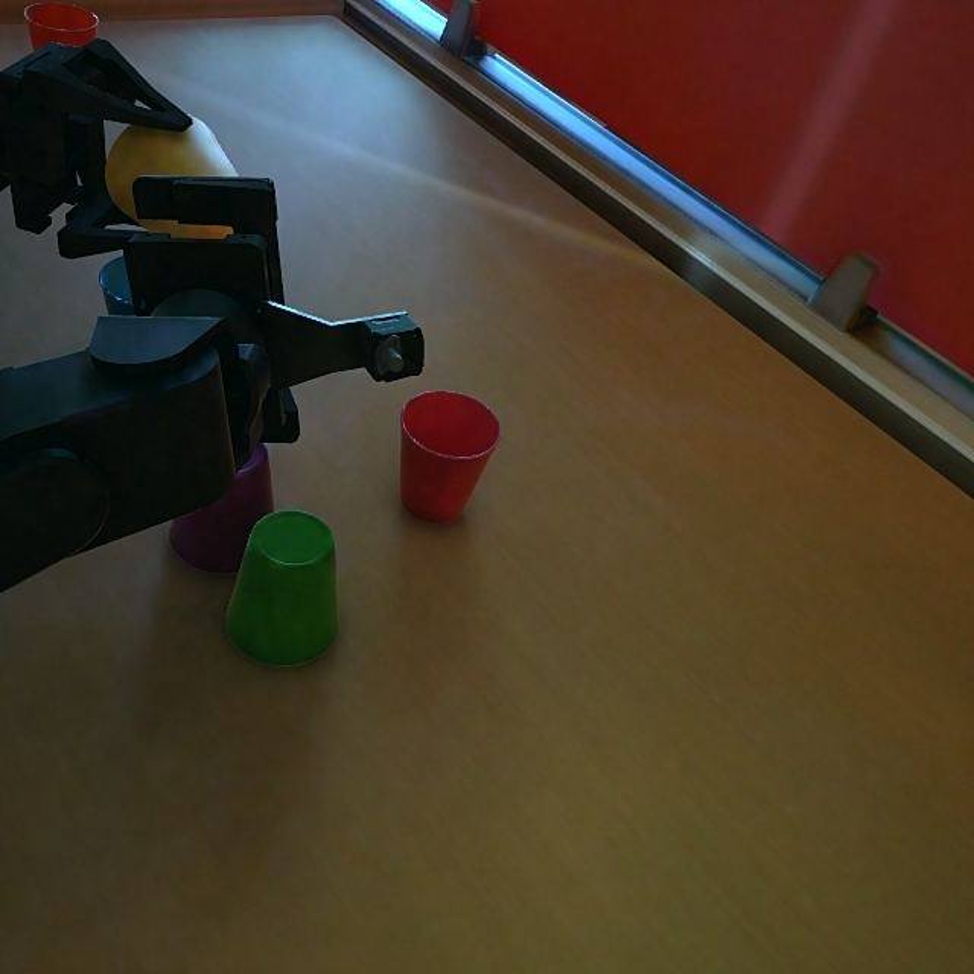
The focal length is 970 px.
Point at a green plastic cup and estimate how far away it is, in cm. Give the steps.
Pixel: (302, 601)
Edge pixels: (282, 510), (282, 666)
Apparent size = 666 - 510 = 156 px
True size ≈ 10.3 cm
Depth = focal length × true size / apparent size = 970 × 10.3 / 156 = 64.0 cm
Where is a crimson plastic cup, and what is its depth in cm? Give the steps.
Pixel: (443, 466)
Edge pixels: (450, 391), (450, 520)
Apparent size = 520 - 391 = 129 px
True size ≈ 10.0 cm
Depth = focal length × true size / apparent size = 970 × 10.0 / 129 = 75.2 cm
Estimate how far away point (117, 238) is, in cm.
62.1
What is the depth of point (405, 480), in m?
0.737
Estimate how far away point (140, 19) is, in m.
1.332
